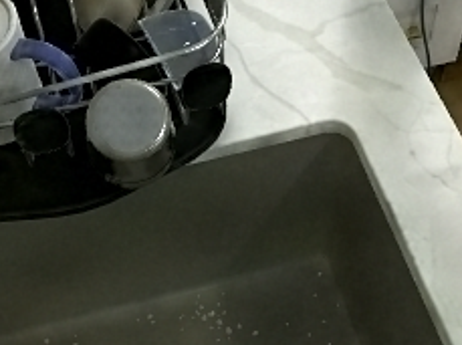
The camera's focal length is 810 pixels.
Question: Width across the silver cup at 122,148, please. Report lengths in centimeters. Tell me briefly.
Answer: The real width of the silver cup at 122,148 is roughly 6.2 centimetres.

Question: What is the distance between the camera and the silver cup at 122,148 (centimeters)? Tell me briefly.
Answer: The silver cup at 122,148 appears at a camera distance of 53.6 centimetres.

